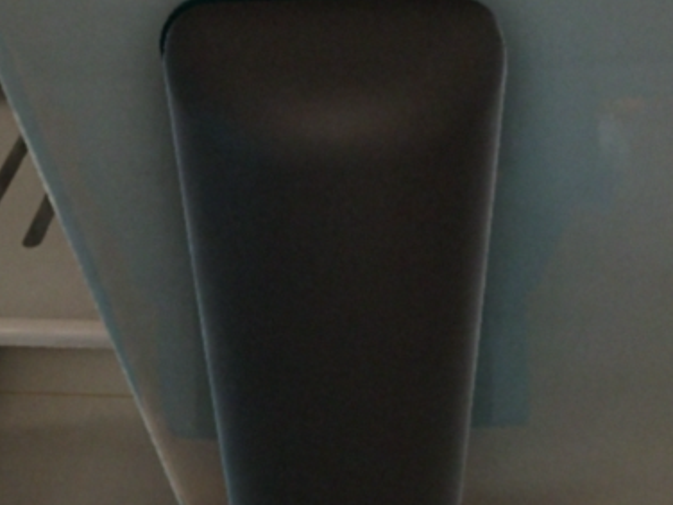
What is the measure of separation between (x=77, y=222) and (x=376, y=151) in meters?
0.029

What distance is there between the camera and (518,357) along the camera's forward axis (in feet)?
0.232

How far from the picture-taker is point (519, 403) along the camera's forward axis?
77 mm

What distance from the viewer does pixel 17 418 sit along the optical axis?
366 mm

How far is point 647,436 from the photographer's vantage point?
8.4 centimetres

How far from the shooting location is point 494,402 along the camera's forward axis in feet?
0.252

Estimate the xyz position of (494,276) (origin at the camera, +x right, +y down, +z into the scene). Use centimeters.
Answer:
(1.3, 0.2, 6.1)

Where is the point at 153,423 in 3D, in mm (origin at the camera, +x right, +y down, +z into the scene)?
(-20, 18, 80)

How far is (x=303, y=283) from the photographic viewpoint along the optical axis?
0.042 m

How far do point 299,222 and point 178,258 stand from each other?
22mm

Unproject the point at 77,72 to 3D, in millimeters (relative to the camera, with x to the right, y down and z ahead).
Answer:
(-16, -11, 45)

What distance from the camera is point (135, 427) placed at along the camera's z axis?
1.185 feet

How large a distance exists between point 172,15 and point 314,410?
0.026 m

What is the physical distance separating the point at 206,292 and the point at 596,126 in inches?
1.13

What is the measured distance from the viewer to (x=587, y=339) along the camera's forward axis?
0.069 meters

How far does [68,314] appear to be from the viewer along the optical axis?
0.662ft

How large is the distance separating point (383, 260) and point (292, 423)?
1.4cm
